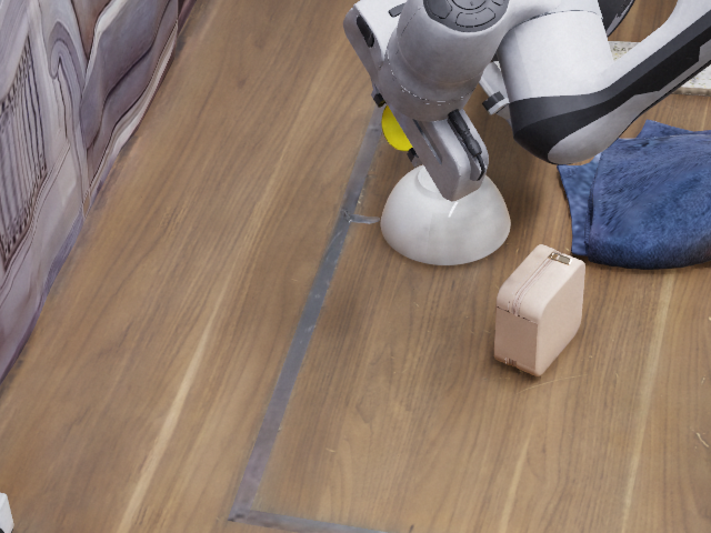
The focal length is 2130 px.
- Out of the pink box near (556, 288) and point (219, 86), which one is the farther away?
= point (219, 86)
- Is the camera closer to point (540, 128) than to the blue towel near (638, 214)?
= Yes
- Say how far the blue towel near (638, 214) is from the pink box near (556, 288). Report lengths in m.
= 0.21
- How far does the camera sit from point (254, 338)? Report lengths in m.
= 2.17
